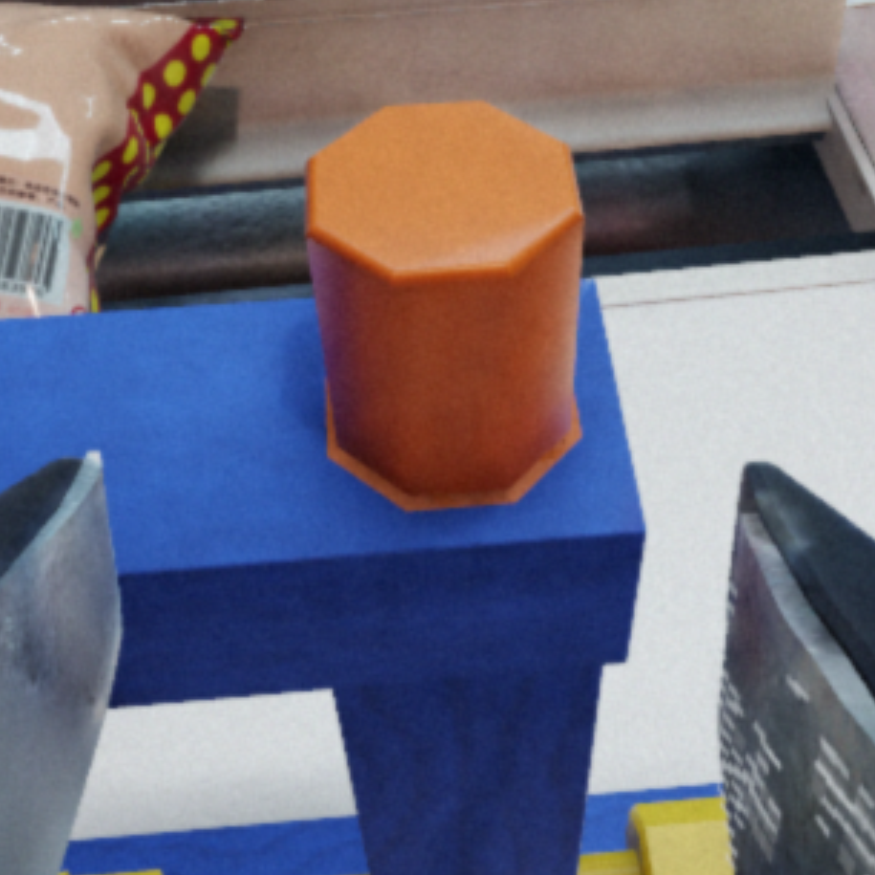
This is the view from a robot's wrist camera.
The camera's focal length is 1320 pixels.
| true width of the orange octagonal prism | 2.0 cm |
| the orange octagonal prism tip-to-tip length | 3.1 cm |
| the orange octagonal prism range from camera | 9.7 cm |
